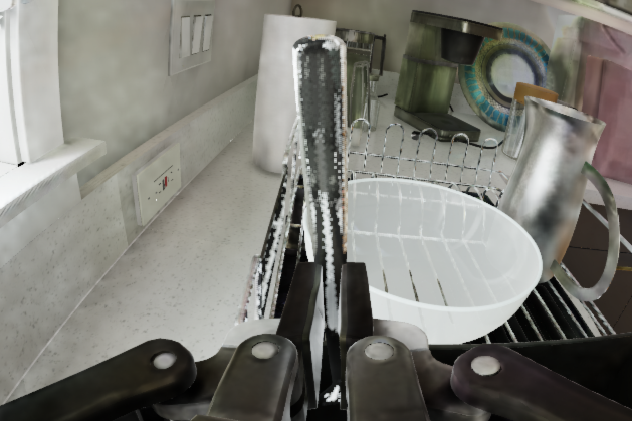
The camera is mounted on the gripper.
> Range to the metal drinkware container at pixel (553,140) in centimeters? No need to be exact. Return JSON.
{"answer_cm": 31}
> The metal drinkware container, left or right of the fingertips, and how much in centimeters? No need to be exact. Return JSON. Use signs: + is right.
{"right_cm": 18}
